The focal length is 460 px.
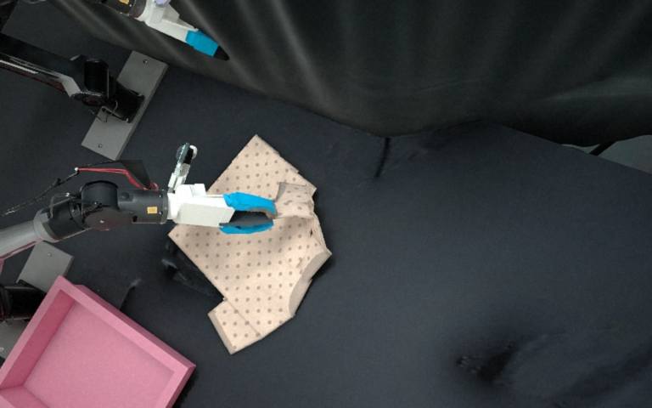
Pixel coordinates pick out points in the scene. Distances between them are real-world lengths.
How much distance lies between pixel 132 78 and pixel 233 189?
16.46 inches

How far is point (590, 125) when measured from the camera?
3.526 feet

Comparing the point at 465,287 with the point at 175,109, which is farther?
the point at 175,109

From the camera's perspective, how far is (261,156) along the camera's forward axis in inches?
42.59

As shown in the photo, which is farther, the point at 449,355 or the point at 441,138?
the point at 441,138

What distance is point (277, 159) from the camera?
106.4cm

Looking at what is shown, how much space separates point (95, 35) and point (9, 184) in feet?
1.48

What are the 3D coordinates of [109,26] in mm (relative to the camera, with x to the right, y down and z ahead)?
(-510, -418, 1086)

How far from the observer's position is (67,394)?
3.460 ft

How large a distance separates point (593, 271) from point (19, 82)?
4.894 ft

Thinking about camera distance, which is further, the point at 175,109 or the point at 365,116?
the point at 175,109

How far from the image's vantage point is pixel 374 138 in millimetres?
1051

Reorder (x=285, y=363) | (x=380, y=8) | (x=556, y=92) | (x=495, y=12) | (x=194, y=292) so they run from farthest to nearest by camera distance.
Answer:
(x=194, y=292) > (x=285, y=363) > (x=556, y=92) > (x=495, y=12) > (x=380, y=8)

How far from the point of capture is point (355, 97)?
88.0cm

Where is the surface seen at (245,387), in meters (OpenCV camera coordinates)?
(-0.173, 0.394, 0.991)

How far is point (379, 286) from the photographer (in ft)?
3.23

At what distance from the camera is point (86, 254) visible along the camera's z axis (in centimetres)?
112.2

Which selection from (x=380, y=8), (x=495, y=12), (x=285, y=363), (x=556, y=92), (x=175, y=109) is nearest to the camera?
(x=380, y=8)

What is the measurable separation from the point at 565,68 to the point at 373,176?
1.392 ft

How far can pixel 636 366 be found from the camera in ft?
2.82

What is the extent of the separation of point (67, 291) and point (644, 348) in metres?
1.19

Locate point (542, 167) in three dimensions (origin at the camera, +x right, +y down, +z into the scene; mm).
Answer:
(457, -76, 973)

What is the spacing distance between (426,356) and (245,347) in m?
0.39
